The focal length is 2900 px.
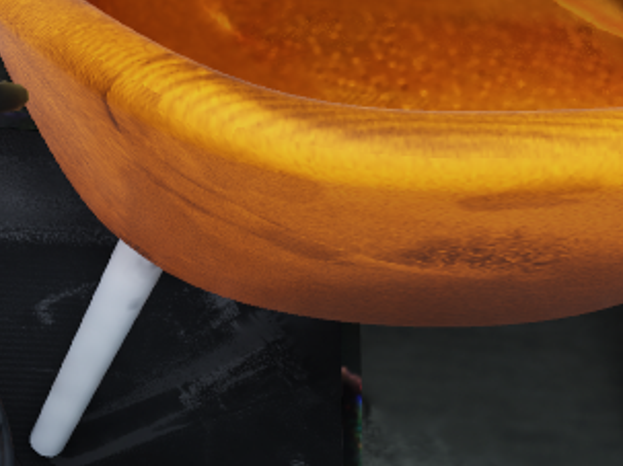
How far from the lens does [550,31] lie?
194.4 cm

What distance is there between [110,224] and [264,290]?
13.8 centimetres

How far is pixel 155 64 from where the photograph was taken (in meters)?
1.496

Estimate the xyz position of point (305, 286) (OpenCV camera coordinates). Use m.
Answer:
(-0.004, 0.032, 1.740)

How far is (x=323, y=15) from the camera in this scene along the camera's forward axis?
192.8cm

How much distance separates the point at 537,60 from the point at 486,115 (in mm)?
473

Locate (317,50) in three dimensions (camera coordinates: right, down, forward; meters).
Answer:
(0.004, -0.121, 1.914)

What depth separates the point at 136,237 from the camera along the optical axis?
5.986ft

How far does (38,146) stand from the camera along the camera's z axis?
92.59 inches

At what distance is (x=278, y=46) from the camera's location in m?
1.913

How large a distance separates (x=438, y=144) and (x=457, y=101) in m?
0.458

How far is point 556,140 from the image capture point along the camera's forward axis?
4.789 feet

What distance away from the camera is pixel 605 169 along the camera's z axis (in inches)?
57.69

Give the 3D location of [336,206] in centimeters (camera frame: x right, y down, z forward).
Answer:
(1.3, -1.4, 150.9)

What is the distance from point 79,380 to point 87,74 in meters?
0.643

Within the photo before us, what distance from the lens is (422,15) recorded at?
193.7cm

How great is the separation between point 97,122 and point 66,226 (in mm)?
753
